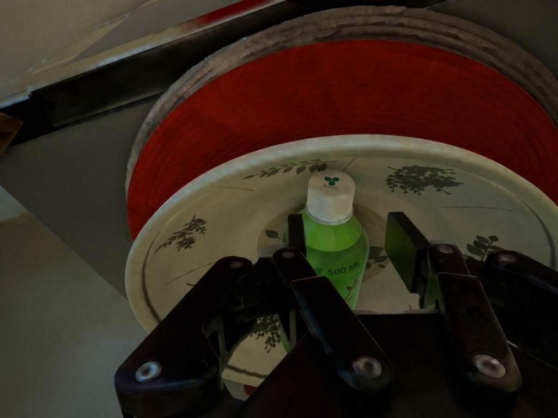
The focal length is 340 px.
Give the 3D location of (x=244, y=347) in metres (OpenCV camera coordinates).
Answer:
(-0.038, 0.151, 0.374)

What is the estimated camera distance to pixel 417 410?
7.0 cm

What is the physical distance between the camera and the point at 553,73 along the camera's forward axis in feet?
0.724

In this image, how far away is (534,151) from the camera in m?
0.237

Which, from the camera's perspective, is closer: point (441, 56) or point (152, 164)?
point (441, 56)

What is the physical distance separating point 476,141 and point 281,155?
15.2cm

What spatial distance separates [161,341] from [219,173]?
0.344 ft

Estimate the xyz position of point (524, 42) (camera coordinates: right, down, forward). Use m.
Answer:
(0.149, -0.101, 0.209)

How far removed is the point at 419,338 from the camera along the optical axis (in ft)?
0.290

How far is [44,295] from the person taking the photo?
813 mm

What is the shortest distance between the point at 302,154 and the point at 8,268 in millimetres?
1075

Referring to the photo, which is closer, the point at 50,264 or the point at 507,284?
the point at 507,284

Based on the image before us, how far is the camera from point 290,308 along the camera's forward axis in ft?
0.354

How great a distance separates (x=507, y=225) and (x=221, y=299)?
225 mm

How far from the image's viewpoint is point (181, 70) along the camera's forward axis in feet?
0.752

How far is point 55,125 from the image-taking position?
10.18 inches

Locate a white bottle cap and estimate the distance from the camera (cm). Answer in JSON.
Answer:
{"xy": [332, 199], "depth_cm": 21.2}

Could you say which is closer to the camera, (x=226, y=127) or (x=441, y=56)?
(x=441, y=56)
